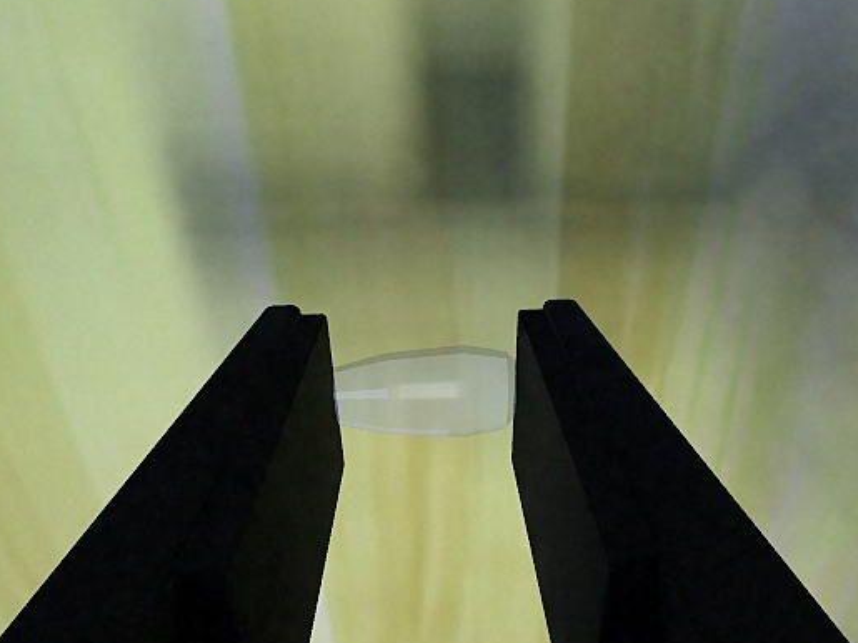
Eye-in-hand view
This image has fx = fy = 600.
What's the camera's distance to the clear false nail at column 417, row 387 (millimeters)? That's 72 millimetres.
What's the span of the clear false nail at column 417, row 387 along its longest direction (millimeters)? I'd put the clear false nail at column 417, row 387 at 22 millimetres.
